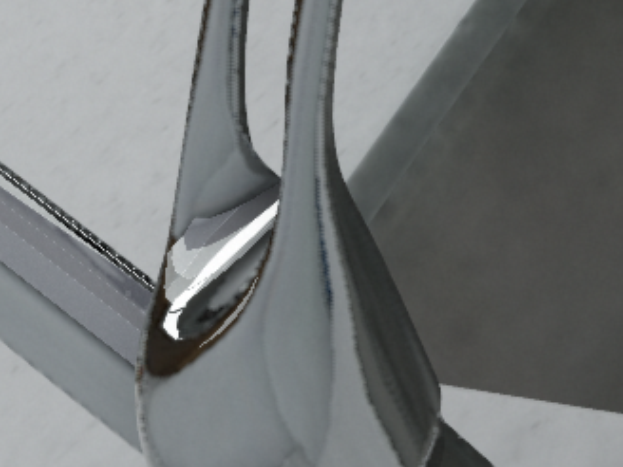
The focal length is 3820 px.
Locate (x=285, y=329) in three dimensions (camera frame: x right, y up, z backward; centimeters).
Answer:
(-0.4, -1.5, -58.2)

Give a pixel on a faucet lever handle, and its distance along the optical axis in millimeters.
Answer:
(304, 462), 583 millimeters

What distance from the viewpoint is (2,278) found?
672 millimetres

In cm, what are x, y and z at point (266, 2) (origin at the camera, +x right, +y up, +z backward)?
(-1.1, 5.5, -91.8)

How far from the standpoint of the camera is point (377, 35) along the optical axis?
0.87 metres

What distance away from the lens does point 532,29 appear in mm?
858

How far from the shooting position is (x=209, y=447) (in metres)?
0.58

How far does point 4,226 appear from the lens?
0.68 meters

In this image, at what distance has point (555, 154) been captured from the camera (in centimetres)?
86.3

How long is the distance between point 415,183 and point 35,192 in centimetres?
17.8

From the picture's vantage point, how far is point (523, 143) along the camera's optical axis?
85.8 cm

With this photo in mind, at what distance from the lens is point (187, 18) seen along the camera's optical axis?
3.096ft
